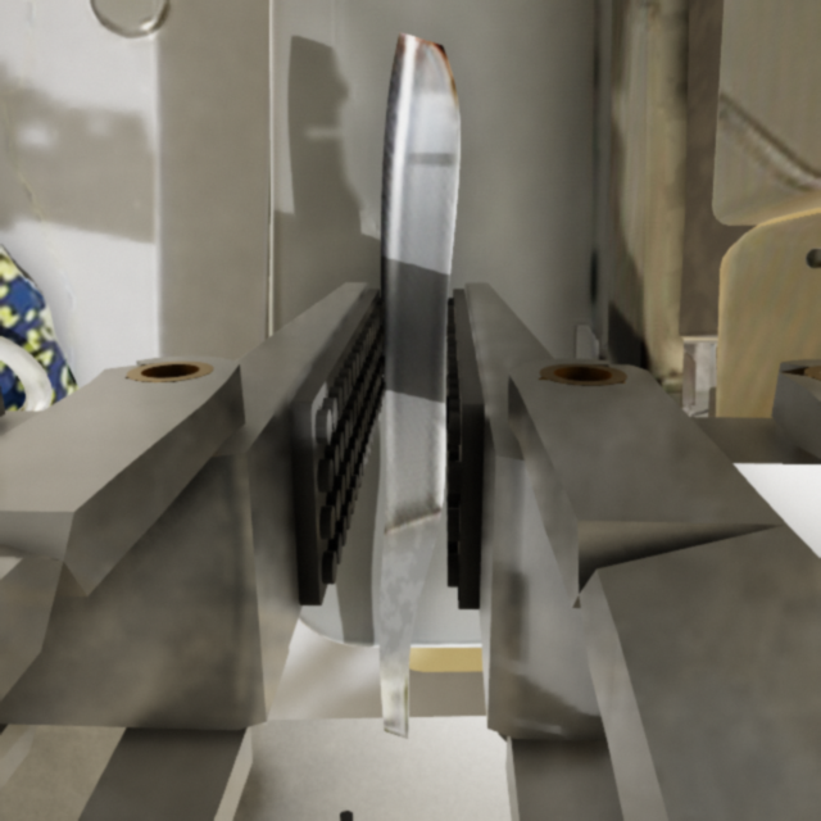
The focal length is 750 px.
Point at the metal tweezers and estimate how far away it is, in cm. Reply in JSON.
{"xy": [421, 344], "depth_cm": 13.2}
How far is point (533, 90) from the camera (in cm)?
16.4
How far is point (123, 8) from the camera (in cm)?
24.8
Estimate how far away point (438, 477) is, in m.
0.139
